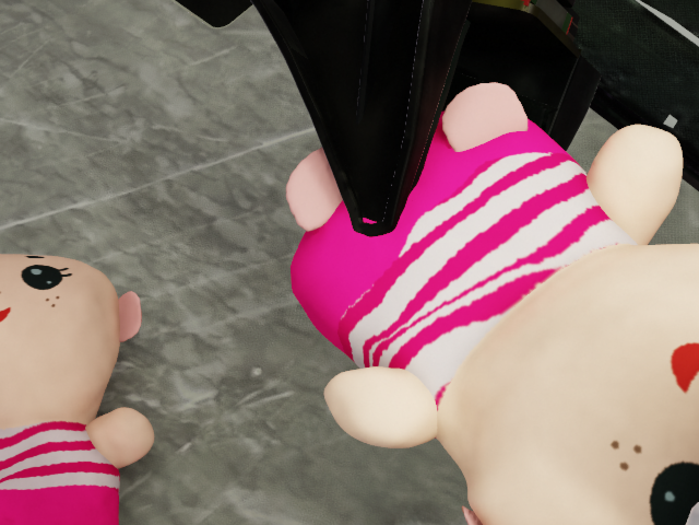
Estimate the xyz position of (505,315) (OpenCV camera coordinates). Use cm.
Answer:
(4.3, 1.4, 41.8)

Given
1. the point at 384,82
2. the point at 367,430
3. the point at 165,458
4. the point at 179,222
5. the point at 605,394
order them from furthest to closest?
1. the point at 179,222
2. the point at 165,458
3. the point at 384,82
4. the point at 367,430
5. the point at 605,394

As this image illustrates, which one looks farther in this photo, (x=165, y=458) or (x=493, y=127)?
(x=165, y=458)

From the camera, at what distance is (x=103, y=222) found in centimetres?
86.5

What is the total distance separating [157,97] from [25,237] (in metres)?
0.12

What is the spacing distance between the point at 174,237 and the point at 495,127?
1.436 feet

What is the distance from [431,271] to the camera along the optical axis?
422 millimetres

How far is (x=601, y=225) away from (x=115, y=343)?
37.5 centimetres

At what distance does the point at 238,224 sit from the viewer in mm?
860

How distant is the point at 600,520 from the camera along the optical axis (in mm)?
375

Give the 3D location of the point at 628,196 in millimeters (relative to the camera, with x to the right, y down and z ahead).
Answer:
(79, -19, 435)

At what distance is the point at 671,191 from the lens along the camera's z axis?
44.0cm

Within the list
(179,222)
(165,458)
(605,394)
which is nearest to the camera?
(605,394)

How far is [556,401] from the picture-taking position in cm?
38.3

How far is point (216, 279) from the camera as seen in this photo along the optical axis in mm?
841

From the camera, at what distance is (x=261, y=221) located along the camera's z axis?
0.86 meters

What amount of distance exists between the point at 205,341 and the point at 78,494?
0.14m

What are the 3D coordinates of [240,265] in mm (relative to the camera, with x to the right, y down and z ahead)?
(-60, 2, 845)

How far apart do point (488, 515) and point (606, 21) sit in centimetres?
58.9

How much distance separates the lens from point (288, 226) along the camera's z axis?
0.86 m

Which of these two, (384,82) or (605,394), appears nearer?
(605,394)

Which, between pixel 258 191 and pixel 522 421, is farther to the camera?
pixel 258 191

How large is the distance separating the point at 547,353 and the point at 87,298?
0.40 metres
